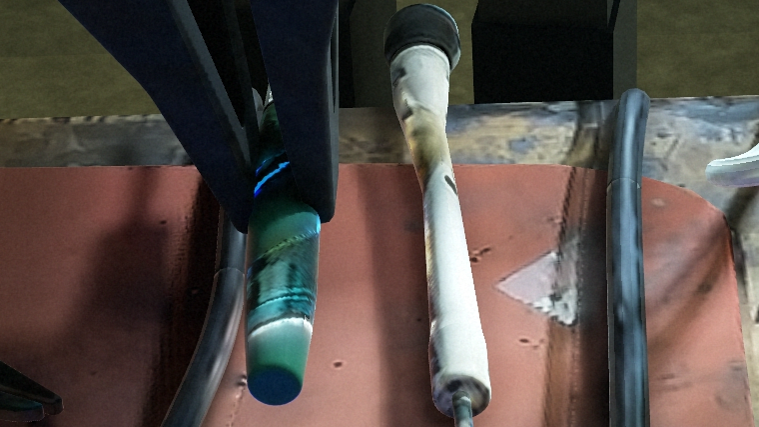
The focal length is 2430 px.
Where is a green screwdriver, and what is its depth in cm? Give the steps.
Pixel: (287, 256)
Edges: (246, 243), (319, 247)
Size in pixels = √((319 - 246)² + (247 - 243)²) = 73 px
Real size ≈ 1.0 cm
Depth = focal length × real size / size in pixels = 2430 × 1.0 / 73 = 33.3 cm
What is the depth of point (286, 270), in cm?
33.1
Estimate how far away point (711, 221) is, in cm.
37.9
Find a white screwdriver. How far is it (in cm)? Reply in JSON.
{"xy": [424, 71], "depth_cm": 40.0}
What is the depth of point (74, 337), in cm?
36.6
